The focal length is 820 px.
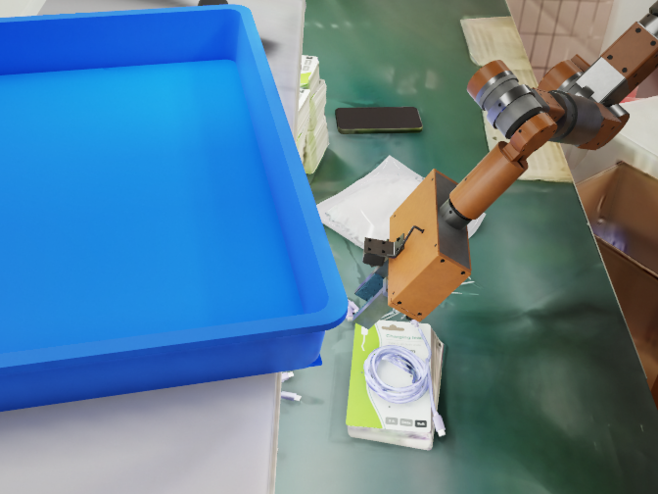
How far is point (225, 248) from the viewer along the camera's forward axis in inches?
22.10

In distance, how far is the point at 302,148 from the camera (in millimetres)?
1342

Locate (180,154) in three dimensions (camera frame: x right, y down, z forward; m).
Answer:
(-0.116, -0.073, 0.649)

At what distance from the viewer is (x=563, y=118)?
89.7 centimetres

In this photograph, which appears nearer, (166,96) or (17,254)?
(17,254)

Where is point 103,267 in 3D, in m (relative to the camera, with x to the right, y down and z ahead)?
(-0.149, 0.013, 0.543)

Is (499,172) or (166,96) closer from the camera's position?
(166,96)

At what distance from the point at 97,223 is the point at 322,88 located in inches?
34.15

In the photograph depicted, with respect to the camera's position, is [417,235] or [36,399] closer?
[36,399]

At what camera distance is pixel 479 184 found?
84.5 centimetres

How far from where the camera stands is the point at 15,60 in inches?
28.94

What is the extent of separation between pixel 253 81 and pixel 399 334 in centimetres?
48.8

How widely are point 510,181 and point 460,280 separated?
11.3 cm

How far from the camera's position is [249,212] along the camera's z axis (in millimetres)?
593

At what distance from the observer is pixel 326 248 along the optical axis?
49.2cm

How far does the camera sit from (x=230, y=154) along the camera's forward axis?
0.65 metres

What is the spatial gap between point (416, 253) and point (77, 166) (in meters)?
0.38
